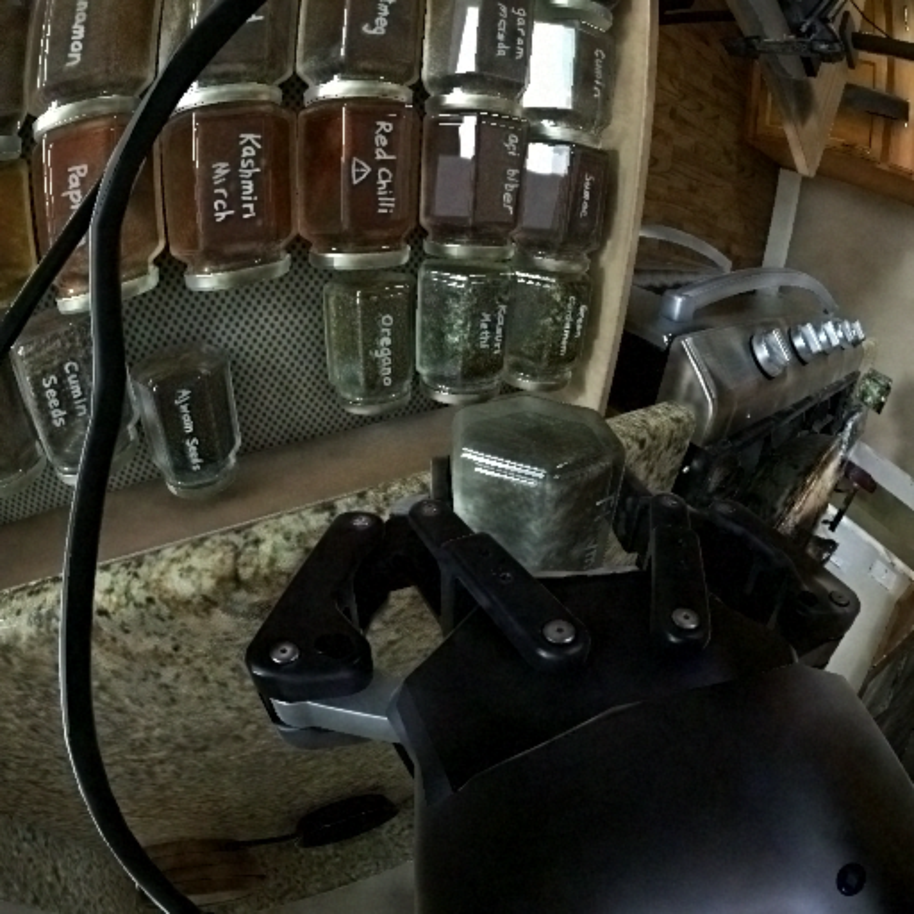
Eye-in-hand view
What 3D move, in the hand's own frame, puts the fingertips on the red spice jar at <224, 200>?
0.139 meters to the left, then 0.120 meters up, then 0.059 meters forward
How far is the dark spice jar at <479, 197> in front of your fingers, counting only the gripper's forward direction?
approximately 0.128 meters
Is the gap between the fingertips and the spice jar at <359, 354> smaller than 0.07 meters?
no
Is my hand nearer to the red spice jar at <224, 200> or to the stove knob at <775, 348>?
the red spice jar
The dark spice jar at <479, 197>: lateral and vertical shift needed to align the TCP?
0.008 meters to the left, then 0.123 meters up
